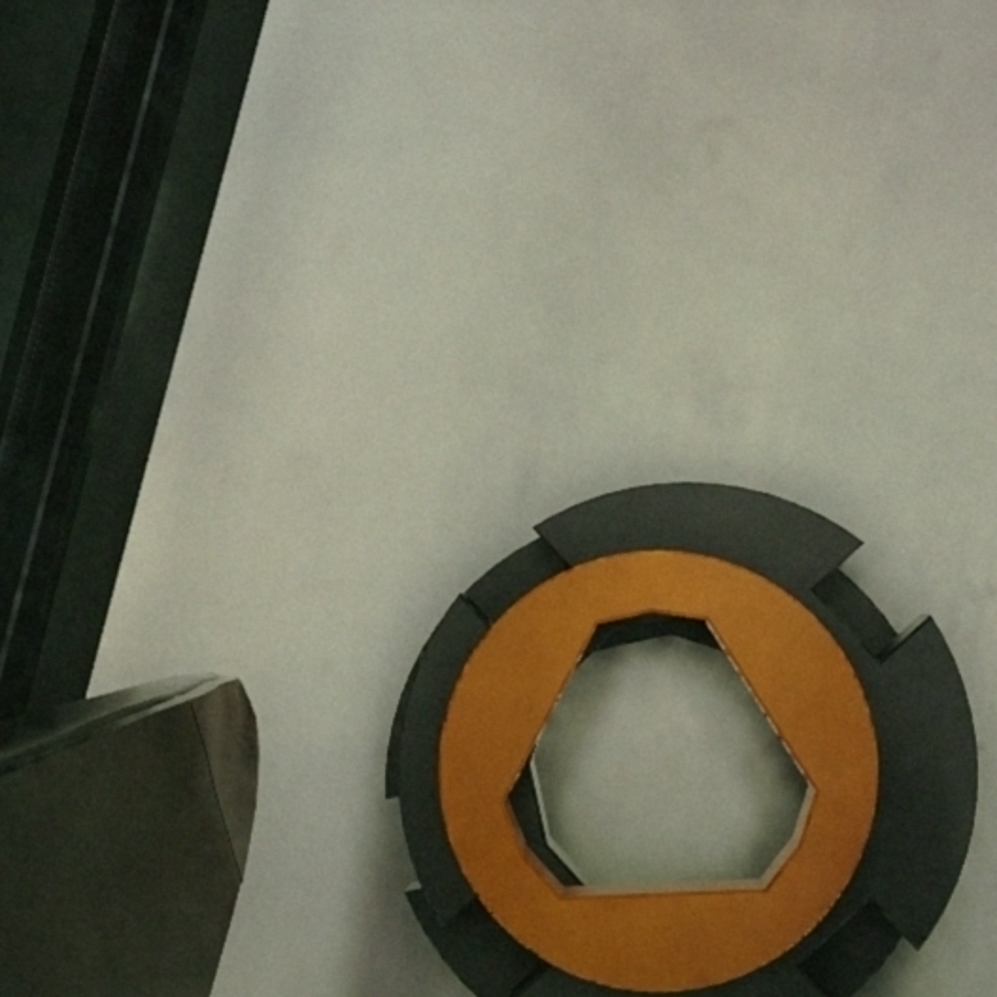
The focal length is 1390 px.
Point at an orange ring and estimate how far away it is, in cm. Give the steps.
Pixel: (620, 924)
Edges: (438, 771), (878, 771)
Size in pixels = 878 − 438 = 440 px
True size ≈ 4.8 cm
Depth = focal length × true size ÷ size in pixels = 1390 × 4.8 ÷ 440 = 15.2 cm
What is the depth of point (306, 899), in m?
0.17
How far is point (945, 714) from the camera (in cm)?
15.8
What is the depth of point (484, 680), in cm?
15.3
